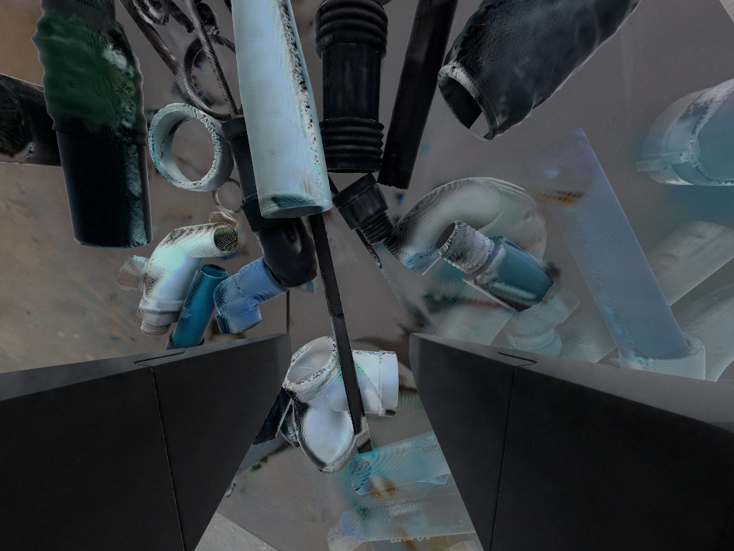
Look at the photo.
For the log: distance between the threaded pipe fitting at (483, 269) and the black pipe coupling at (354, 42)? (in inches)
About 4.8 in.
For the log: distance between the blue elbow at (251, 278) and the white plastic fitting at (160, 297)? (in inches)
About 2.7 in.
For the log: distance between pixel (452, 407) and pixel (334, 13)? (in inches)
About 6.3 in.
